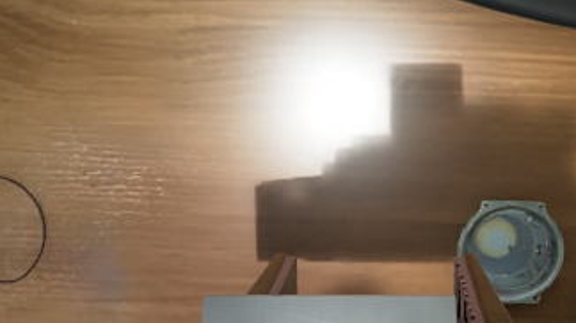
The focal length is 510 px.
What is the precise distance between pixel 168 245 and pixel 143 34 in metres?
0.088

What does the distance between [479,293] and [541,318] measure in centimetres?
9.1

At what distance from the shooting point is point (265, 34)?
0.208 m

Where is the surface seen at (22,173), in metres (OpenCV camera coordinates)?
(-0.104, 0.003, 0.242)

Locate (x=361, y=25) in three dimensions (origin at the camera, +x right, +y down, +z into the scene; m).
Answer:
(0.031, -0.054, 0.199)

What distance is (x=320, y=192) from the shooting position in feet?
0.715

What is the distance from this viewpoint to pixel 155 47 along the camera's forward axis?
0.218 m

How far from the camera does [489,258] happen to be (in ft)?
0.681

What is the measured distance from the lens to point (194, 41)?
0.214 metres

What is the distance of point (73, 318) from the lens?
25.3 cm

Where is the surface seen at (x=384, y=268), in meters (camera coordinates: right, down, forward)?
(0.043, 0.045, 0.220)

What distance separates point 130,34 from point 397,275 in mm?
147

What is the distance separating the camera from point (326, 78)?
0.678ft

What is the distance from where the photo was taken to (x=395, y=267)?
0.219m

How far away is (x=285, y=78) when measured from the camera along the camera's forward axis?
21.0 centimetres
